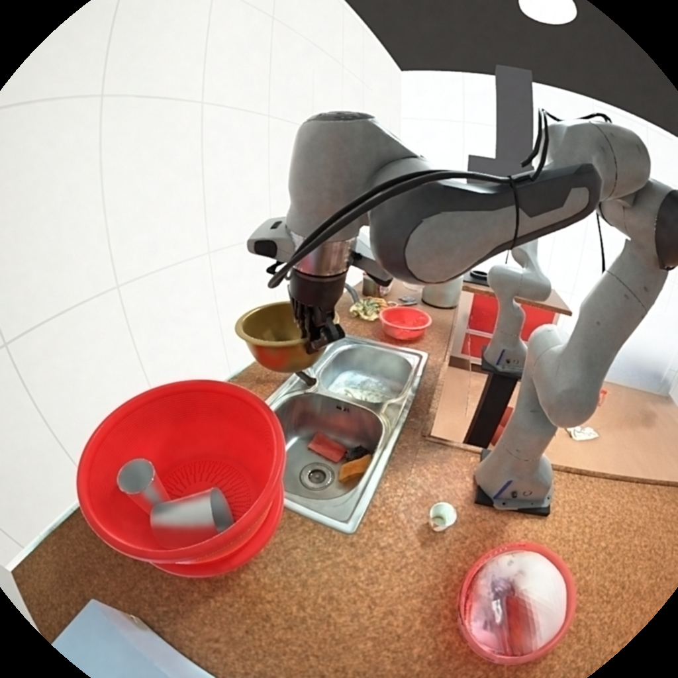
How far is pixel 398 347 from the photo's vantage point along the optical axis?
1169 millimetres

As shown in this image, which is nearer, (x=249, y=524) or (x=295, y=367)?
(x=249, y=524)

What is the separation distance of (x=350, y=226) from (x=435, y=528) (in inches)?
22.70

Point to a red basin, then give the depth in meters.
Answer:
(542, 551), 0.357 meters

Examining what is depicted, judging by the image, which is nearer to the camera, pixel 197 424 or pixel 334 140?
pixel 334 140

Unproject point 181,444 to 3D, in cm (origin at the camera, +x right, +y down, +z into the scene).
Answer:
(-36.2, 24.3, 56.9)

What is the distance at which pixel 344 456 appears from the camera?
3.036 ft

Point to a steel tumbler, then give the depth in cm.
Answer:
(143,486), 42.9 cm

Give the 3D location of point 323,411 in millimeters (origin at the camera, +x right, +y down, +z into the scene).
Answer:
(-53, 249, 971)

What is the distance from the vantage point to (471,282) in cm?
200.1

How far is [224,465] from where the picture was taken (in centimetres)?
56.2

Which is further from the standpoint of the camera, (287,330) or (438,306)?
(438,306)

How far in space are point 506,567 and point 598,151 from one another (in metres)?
0.639

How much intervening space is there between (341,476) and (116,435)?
2.087 feet

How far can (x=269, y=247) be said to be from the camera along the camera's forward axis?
32.0cm

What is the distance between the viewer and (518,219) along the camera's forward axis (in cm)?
19.3

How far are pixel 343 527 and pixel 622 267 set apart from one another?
708 millimetres

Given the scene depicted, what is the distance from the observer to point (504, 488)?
50.5cm

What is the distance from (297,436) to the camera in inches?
38.96
